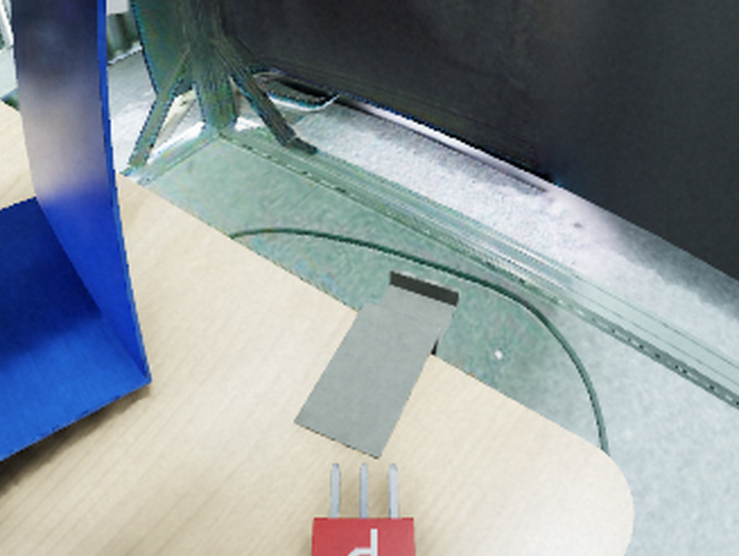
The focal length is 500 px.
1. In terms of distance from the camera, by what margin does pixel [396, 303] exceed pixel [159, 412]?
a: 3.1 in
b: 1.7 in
b
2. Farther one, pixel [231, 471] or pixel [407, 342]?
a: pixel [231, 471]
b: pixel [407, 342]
b
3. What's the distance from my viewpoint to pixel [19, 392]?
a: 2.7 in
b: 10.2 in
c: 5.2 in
c
